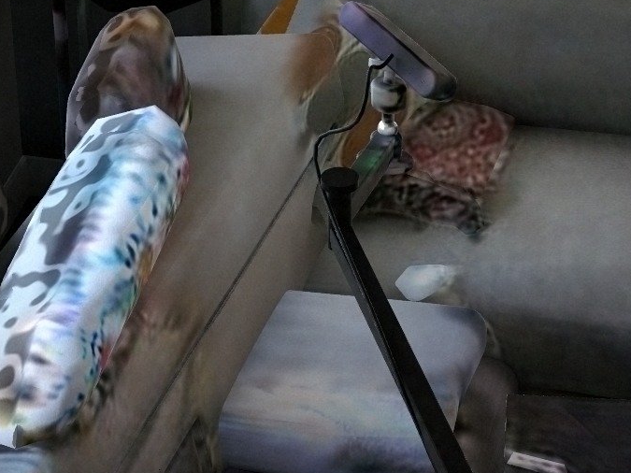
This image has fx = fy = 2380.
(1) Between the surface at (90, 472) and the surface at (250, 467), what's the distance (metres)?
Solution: Approximately 0.42 metres
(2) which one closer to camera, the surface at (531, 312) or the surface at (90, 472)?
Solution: The surface at (90, 472)
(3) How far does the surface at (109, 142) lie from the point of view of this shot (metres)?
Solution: Approximately 3.15 metres
